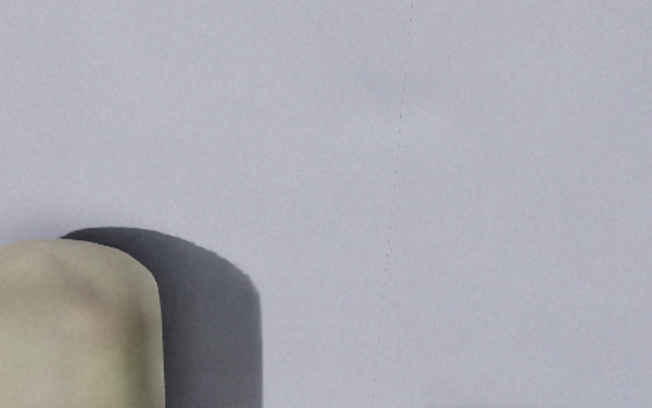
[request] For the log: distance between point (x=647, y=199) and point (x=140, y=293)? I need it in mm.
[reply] 61
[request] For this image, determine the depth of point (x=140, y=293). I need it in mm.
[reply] 99
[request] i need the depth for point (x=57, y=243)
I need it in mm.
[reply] 102
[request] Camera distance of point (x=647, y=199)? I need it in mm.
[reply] 107
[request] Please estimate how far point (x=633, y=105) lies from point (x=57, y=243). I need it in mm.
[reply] 68
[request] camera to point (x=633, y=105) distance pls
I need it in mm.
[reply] 103
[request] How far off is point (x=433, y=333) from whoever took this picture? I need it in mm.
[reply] 116
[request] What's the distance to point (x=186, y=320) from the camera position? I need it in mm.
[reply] 118
